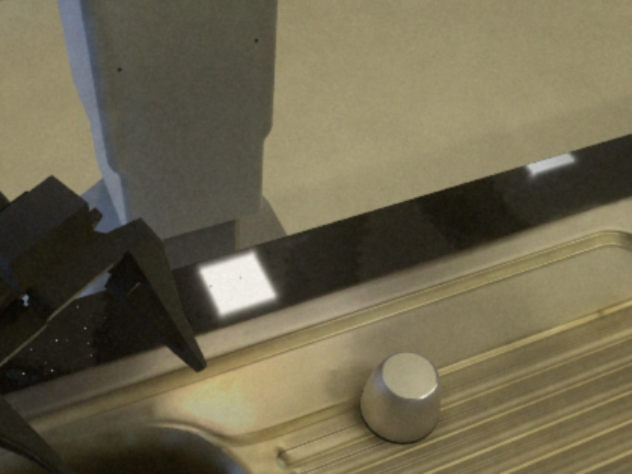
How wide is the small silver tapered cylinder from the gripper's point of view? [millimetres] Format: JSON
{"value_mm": 62}

